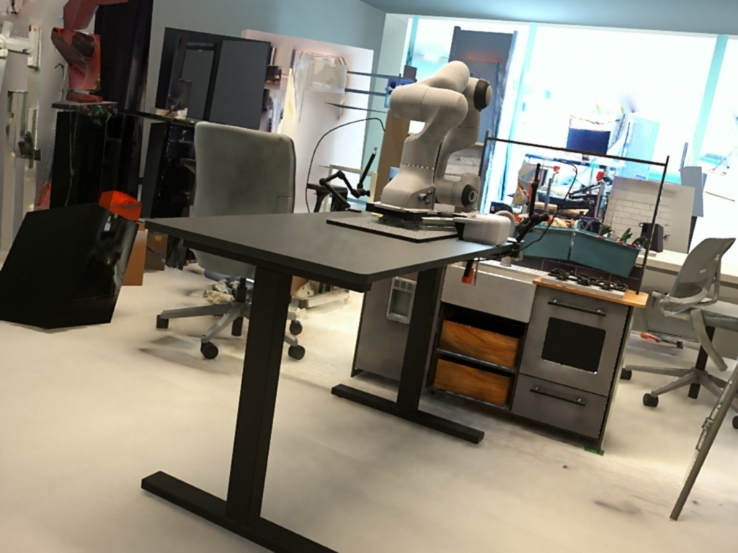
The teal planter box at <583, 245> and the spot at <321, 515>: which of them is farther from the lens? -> teal planter box at <583, 245>
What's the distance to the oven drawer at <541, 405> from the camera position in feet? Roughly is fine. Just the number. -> 9
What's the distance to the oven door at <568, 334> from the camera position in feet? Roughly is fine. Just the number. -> 9
